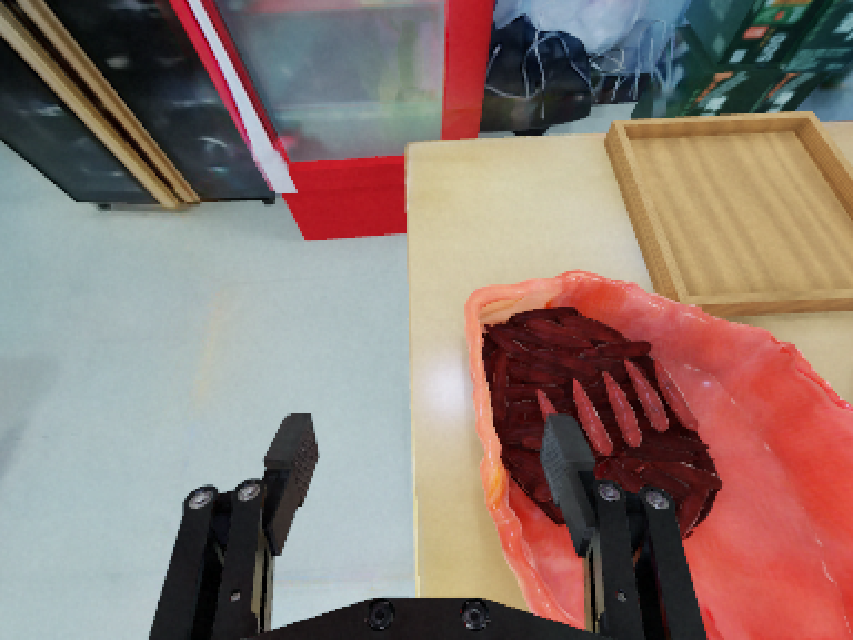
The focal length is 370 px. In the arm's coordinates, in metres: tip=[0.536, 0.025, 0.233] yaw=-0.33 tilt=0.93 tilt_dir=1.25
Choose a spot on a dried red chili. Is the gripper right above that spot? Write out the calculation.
Dried red chili: pixel (654, 407)
Where the gripper would land: (434, 471)
Offset right in the image ≈ 0.145 m
Offset up in the image ≈ 0.036 m
Image right, in the arm's axes = (cos(yaw), sin(yaw)) = (cos(-0.33), sin(-0.33)) = (0.946, -0.324)
Image up, in the arm's axes = (-sin(yaw), cos(yaw)) = (0.324, 0.946)
Move = offset right * image right + offset up * image up = 0.145 * (0.946, -0.324) + 0.036 * (0.324, 0.946) = (0.149, -0.013) m
Goal = tip + move = (0.536, 0.025) + (0.149, -0.013) = (0.685, 0.012) m
Distance to move = sqrt(0.149^2 + (-0.013)^2) = 0.150 m
Lined up (within 0.02 m)? 0.150 >= 0.02, so no
